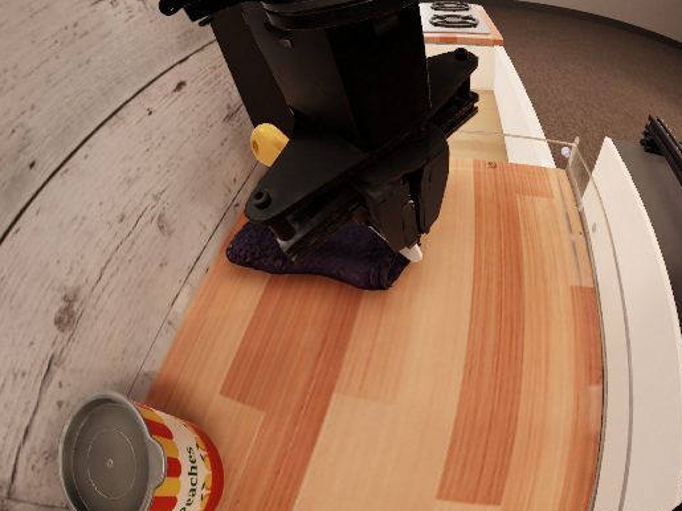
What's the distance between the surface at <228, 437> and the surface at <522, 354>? About 5.9 inches, straight-line.
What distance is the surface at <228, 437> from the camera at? 5.4 inches from the camera.
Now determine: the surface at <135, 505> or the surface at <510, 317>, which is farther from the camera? It's the surface at <510, 317>.
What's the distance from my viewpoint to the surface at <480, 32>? About 15.6 inches from the camera.
